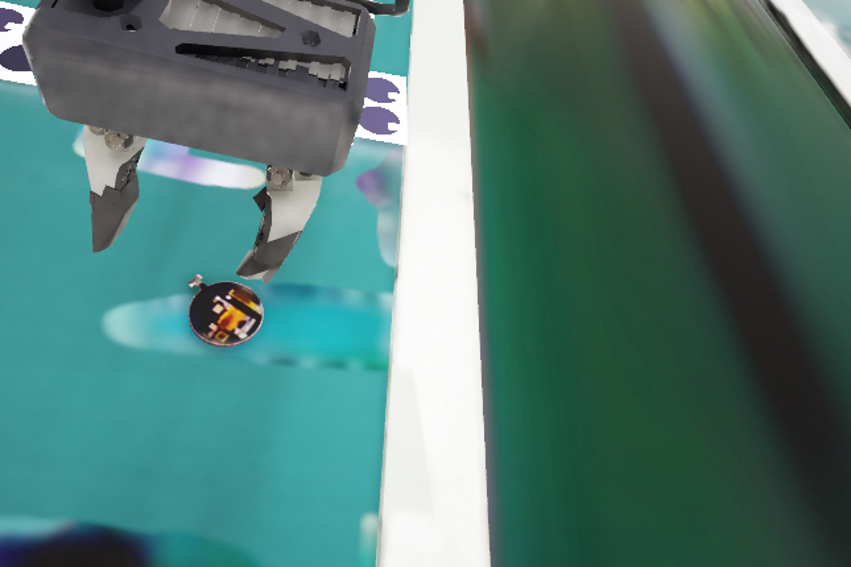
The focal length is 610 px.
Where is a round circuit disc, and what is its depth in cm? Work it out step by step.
Location: (213, 314)
Edge pixels: (188, 306), (262, 321)
Size in pixels = √((262 - 188)² + (321 - 306)²) = 76 px
Physical size ≈ 4.6 cm
Distance from the camera = focal length × physical size / size in pixels = 610 × 4.6 / 76 = 36.9 cm
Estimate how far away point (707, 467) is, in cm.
37.3
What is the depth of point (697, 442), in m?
0.383
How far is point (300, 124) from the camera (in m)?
0.124
